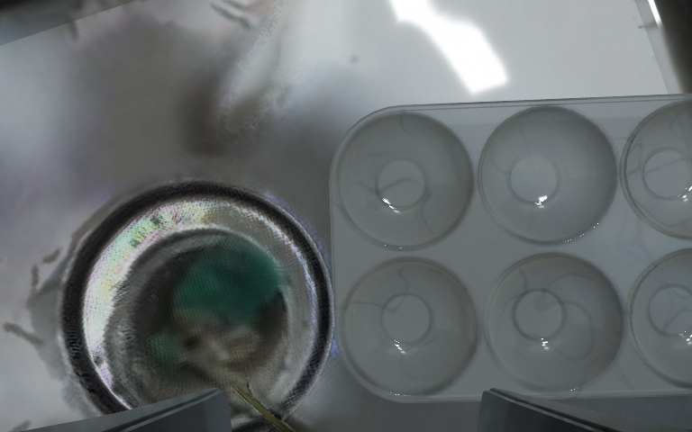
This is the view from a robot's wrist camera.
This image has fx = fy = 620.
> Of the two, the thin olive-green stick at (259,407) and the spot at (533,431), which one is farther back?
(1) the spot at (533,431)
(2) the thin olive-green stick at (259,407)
2
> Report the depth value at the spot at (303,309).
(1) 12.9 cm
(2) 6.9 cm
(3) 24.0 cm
3
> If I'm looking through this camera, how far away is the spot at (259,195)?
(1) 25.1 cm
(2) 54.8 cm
1
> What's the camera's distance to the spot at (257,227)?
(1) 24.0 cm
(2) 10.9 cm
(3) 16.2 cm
1
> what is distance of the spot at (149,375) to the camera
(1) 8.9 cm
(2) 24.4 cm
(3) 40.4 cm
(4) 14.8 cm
2
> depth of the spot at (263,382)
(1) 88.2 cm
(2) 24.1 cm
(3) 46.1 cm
2
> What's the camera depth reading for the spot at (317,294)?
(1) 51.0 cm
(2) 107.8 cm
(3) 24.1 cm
3
